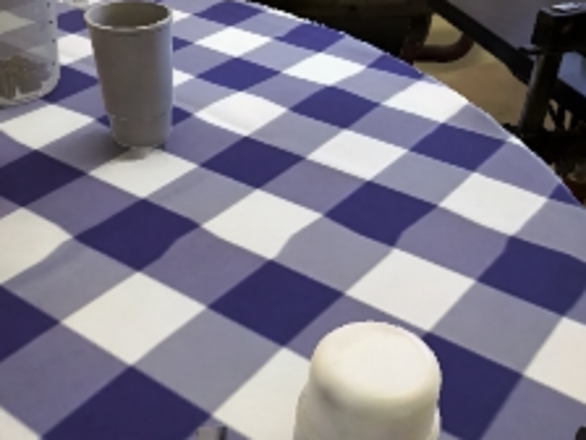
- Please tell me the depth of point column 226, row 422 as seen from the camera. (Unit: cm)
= 24.0
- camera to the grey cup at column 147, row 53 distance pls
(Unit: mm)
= 364
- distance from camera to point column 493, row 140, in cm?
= 42.3
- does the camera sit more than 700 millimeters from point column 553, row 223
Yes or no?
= No.
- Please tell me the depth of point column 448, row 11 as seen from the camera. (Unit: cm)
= 61.3
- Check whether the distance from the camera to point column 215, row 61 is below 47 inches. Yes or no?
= Yes.
